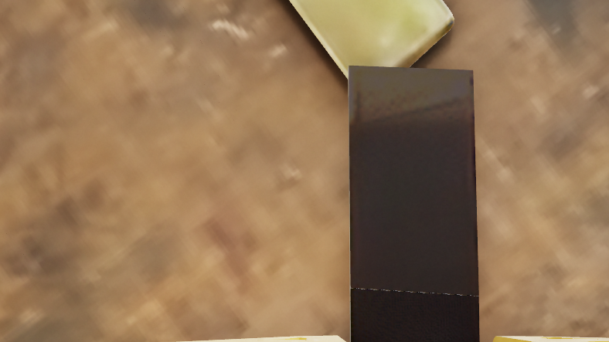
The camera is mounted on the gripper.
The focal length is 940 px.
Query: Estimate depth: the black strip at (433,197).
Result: About 0.112 m.
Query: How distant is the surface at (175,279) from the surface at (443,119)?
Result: About 0.054 m.
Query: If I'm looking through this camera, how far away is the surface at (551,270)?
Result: About 0.146 m.
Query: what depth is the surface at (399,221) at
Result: About 0.111 m.
